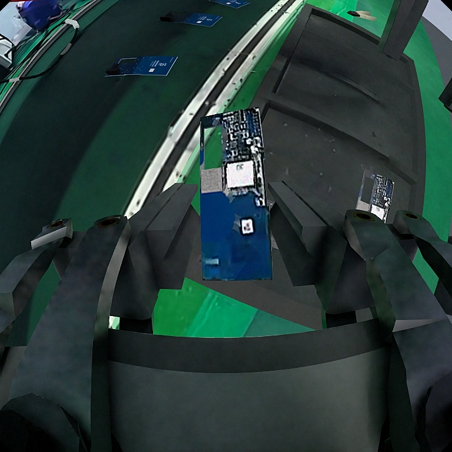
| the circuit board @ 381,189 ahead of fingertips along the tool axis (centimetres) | 7.1 |
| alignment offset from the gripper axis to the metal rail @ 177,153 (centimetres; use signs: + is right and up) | (-5.1, 1.8) |
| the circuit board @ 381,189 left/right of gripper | right |
